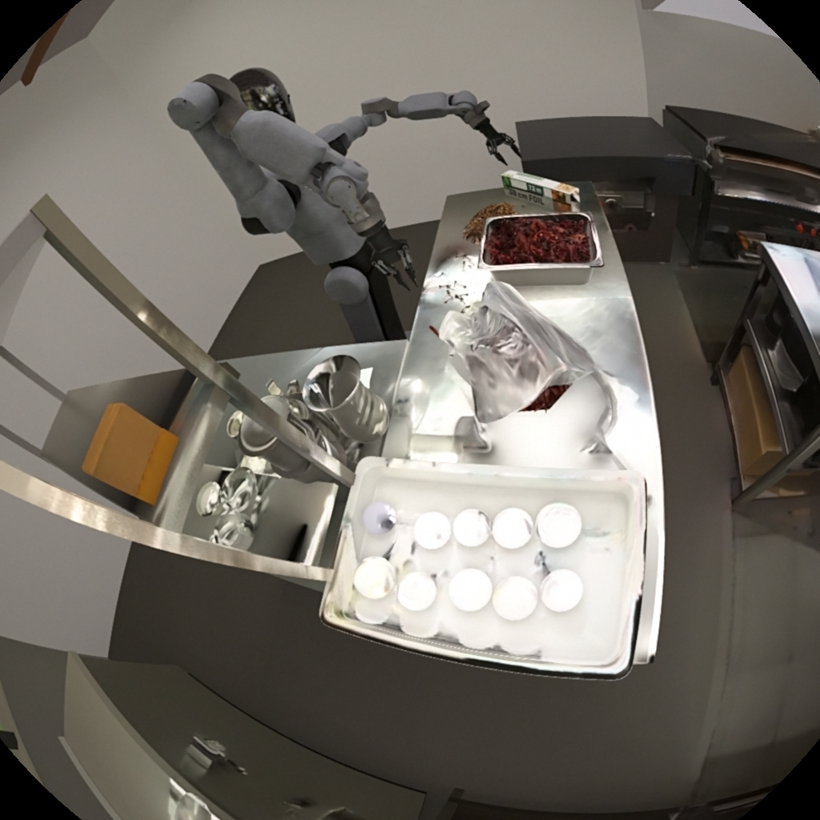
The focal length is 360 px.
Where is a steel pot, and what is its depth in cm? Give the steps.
Location: (339, 371)
Edges: (315, 366), (383, 434)
Apparent span = sqrt((383 - 315)^2 + (434 - 366)^2) = 96 px
True span: about 21.7 cm
Depth = focal length * true span / apparent span = 360 * 21.7 / 96 = 81.4 cm
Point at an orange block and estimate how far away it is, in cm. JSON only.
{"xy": [128, 457], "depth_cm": 32.1}
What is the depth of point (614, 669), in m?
0.40
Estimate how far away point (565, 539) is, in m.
0.56
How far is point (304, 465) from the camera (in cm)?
63.9
